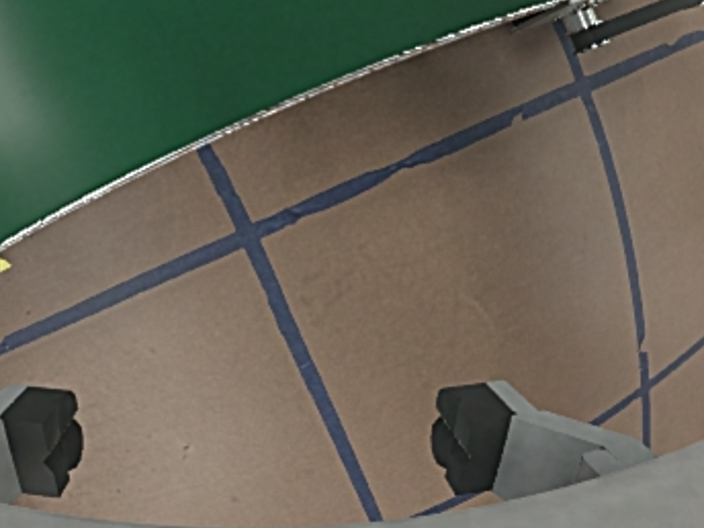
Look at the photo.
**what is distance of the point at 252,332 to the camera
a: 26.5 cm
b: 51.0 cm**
a: 26.5 cm

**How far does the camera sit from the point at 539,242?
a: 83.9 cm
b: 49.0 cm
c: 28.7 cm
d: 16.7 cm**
c: 28.7 cm

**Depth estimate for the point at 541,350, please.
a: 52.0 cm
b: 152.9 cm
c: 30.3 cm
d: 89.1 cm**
c: 30.3 cm

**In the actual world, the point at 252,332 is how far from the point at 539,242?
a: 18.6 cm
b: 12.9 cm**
a: 18.6 cm

